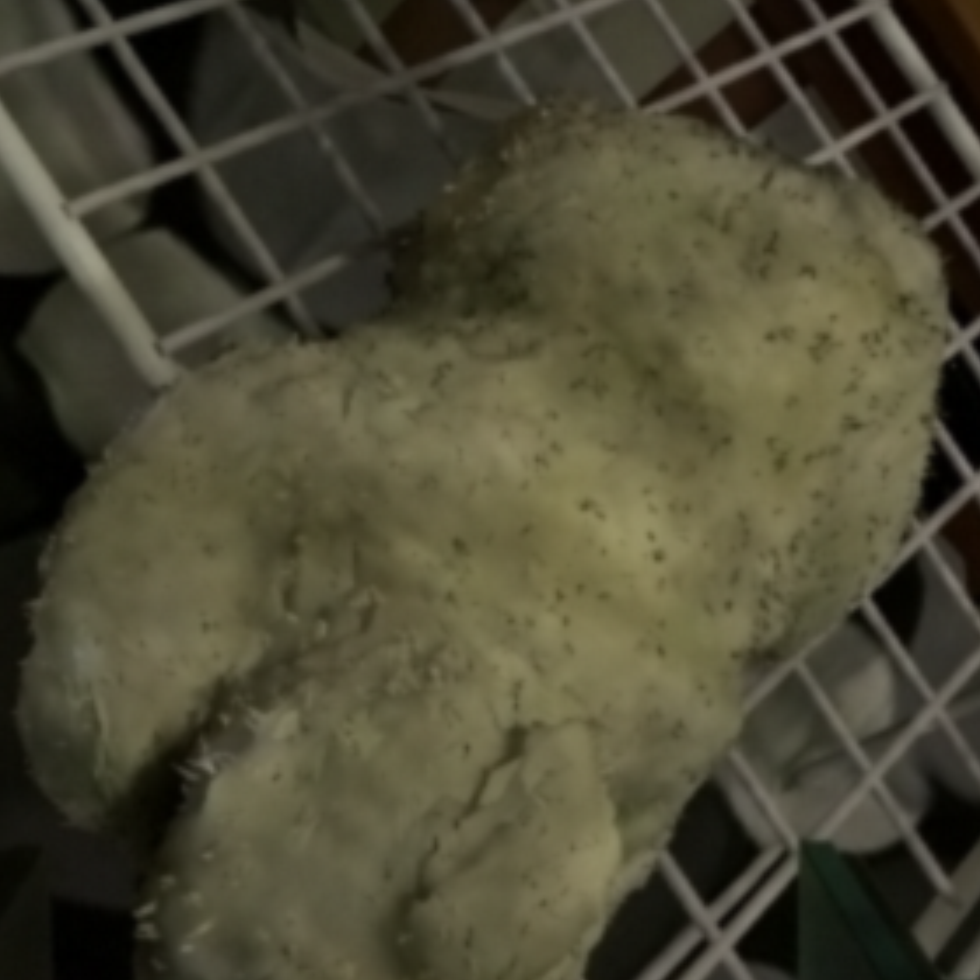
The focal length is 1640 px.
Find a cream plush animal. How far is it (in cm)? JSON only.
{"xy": [572, 561], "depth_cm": 20.3}
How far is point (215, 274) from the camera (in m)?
0.455
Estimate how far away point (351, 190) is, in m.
0.300
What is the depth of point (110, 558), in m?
0.215
